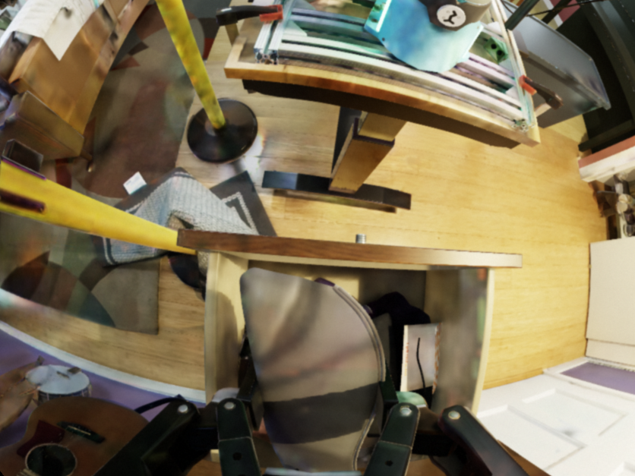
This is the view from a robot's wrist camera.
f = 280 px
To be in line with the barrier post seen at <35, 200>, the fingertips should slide 38 centimetres to the left.
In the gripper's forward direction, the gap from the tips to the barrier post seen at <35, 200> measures 9 centimetres.
